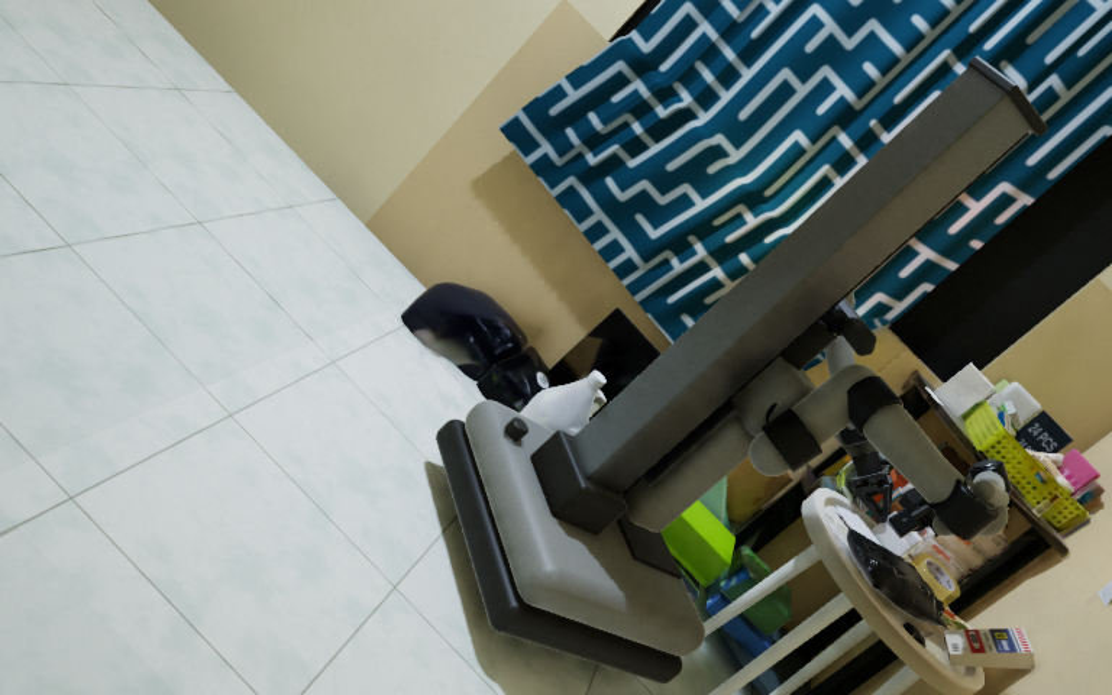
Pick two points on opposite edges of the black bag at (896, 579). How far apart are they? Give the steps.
Physical size ≈ 24.1 cm
Endpoints: (847, 537), (943, 619)
Apparent size = sqrt((943 - 847)^2 + (619 - 537)^2) = 126 px
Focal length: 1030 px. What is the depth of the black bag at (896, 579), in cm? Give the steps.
Distance = focal length * physical size / apparent size = 1030 * 24.1 / 126 = 197.0 cm
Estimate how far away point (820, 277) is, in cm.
167.8
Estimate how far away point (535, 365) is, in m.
2.553
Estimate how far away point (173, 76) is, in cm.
252.5
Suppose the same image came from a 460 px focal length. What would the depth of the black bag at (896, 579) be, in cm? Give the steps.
Distance = focal length * physical size / apparent size = 460 * 24.1 / 126 = 88.0 cm
